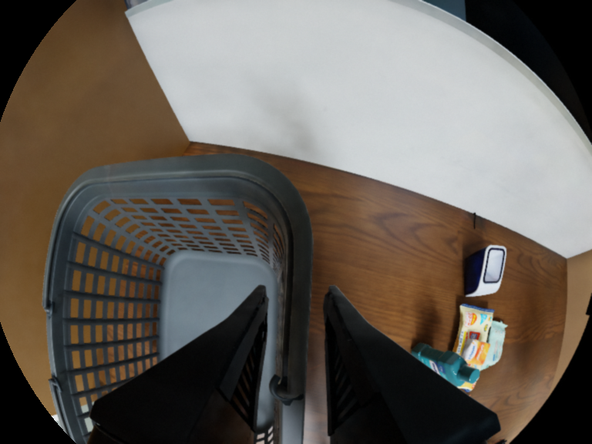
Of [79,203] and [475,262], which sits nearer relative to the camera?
[79,203]

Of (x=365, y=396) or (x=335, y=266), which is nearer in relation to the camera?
(x=365, y=396)

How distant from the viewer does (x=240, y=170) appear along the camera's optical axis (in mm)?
154

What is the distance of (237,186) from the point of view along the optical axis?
0.17 m

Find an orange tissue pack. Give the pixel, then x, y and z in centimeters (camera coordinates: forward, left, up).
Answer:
(480,350), at (27.6, -39.0, -27.1)

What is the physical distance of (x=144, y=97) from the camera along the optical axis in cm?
30.2

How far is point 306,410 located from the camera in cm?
31.1

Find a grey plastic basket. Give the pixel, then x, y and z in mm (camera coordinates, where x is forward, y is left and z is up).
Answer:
(196, 286), at (366, 188, -122)

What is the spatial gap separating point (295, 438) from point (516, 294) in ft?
2.34

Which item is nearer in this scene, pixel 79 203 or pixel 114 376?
pixel 79 203

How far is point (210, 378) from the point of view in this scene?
0.03 metres

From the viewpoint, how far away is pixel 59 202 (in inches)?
7.75

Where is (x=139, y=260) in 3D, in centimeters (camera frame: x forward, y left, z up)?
(29.3, 26.3, -6.4)

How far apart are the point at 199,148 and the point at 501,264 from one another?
80.3 centimetres

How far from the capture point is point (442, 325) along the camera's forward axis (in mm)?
363

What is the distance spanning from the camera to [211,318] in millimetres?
347

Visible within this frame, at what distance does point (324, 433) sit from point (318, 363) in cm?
17.9

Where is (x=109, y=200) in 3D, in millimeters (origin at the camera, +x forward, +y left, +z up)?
(191, 225, 27)

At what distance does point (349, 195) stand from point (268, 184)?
13.42 inches
